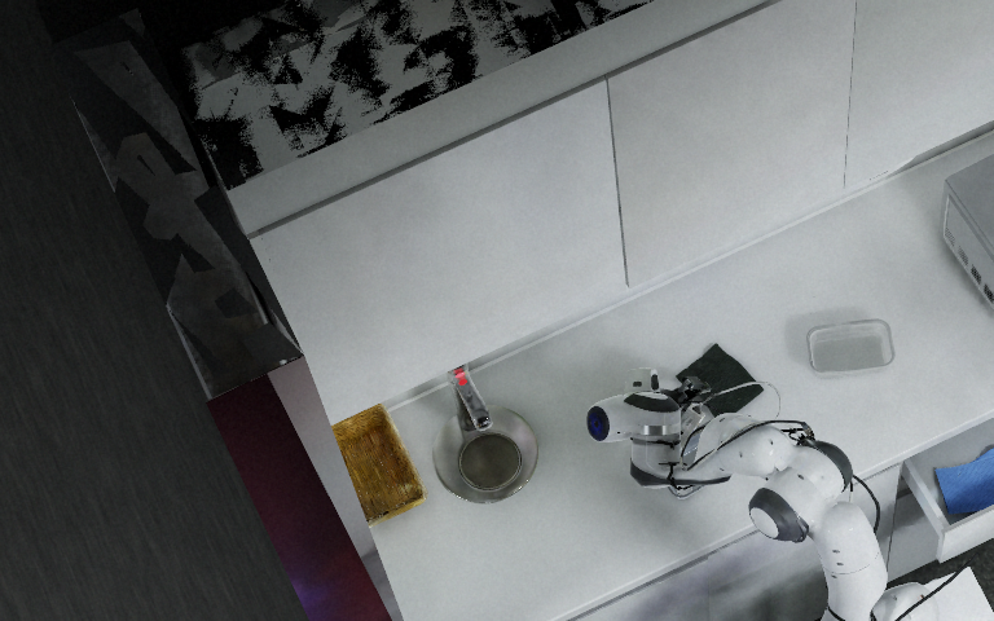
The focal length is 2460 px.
The breadth of the clear plastic container at (x=831, y=353) is about 0.11 m.
To grasp the round metal disc at (x=493, y=461), the gripper must open about 0.12 m.
Looking through the camera, the round metal disc at (x=493, y=461) is about 5.08 m away.
The camera's distance to the clear plastic container at (x=831, y=353) comes out to 5.12 m.
The camera is separated from the white cabinet door at (x=739, y=146) by 4.26 m.
